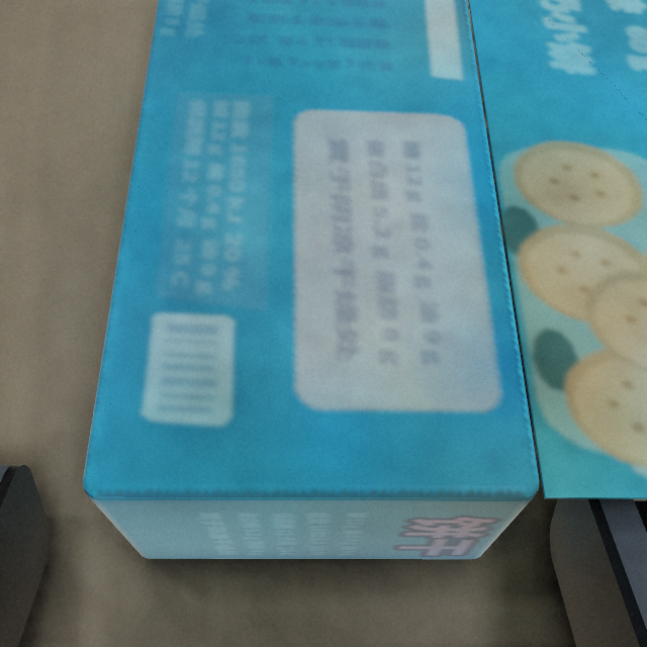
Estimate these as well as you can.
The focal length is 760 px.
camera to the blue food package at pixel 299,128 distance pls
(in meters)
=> It's about 0.128 meters away.
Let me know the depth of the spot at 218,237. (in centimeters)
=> It's roughly 11.7 centimeters from the lens.
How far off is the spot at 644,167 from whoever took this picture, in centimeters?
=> Looks like 12.5 centimeters.
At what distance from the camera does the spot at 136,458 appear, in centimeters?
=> Looks like 10.0 centimeters.
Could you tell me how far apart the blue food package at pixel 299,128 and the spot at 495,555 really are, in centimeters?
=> Roughly 8.1 centimeters in a straight line.
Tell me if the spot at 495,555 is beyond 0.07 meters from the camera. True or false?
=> True
